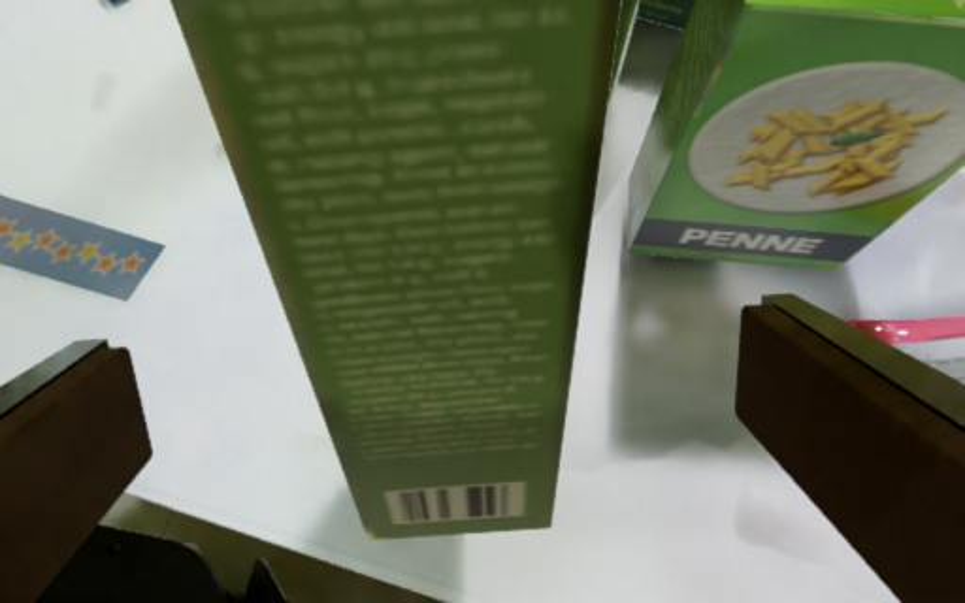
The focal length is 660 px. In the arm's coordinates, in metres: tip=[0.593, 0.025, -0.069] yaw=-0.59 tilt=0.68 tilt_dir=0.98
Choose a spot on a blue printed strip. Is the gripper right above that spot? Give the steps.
Blue printed strip: pixel (104, 260)
Going straight down, the gripper lands at: (453, 423)
Error right in the picture ≈ -0.159 m
Error up in the picture ≈ 0.119 m
Picture right, in the arm's axes = (cos(yaw), sin(yaw)) = (cos(-0.59), sin(-0.59)) = (0.831, -0.556)
Picture up, in the arm's axes = (-sin(yaw), cos(yaw)) = (0.556, 0.831)
Move = error right × picture right + error up × picture up = -0.159 × (0.831, -0.556) + 0.119 × (0.556, 0.831) = (-0.066, 0.187) m
New position = tip + move = (0.593, 0.025) + (-0.066, 0.187) = (0.527, 0.212) m
Length of the move = √((-0.066)² + 0.187²) = 0.198 m
Lined up (within 0.02 m)? 0.198 ≥ 0.02, so no
